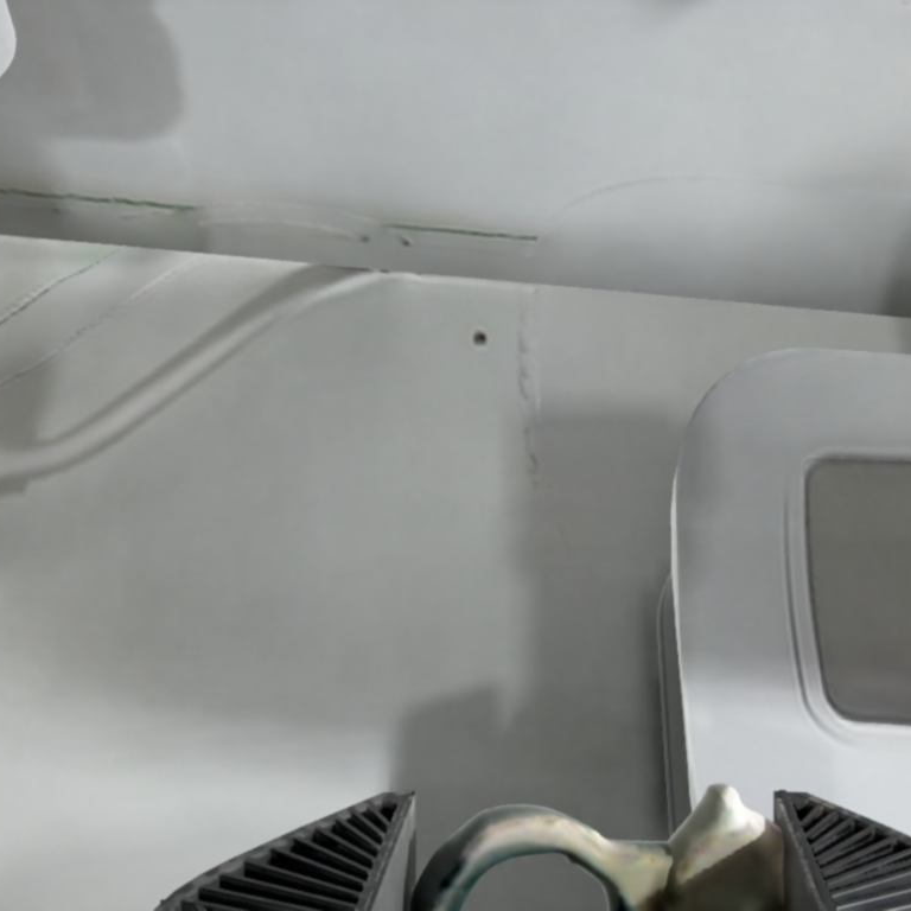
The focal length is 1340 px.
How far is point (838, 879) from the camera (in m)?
0.160
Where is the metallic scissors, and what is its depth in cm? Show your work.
Location: (747, 865)
Edge pixels: (439, 846), (783, 846)
Span in the image = 783 - 439 = 344 px
True span ≈ 4.6 cm
Depth = focal length · true span / span in the image = 1340 · 4.6 / 344 = 17.9 cm
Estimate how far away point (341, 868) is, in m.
0.165
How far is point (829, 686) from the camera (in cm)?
31.5
